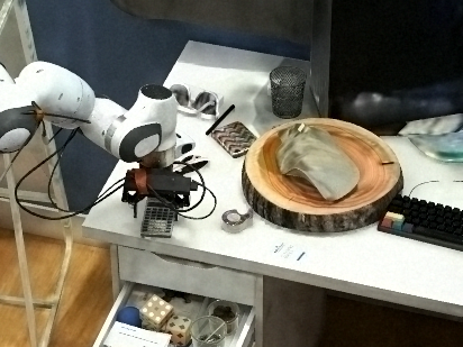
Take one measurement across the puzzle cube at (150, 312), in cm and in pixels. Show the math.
Actual span ≈ 6.9 cm
Endpoints: (141, 307), (168, 321)
Apparent span = sqrt((168 - 141)^2 + (321 - 307)^2) = 30 px
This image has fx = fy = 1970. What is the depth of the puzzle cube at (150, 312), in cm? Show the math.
Distance = focal length * actual span / apparent span = 1970 * 6.9 / 30 = 453.1 cm
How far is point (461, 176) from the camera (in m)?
4.47
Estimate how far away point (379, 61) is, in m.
4.46
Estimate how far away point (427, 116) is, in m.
4.60
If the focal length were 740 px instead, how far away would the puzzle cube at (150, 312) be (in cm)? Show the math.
Distance = focal length * actual span / apparent span = 740 * 6.9 / 30 = 170.2 cm
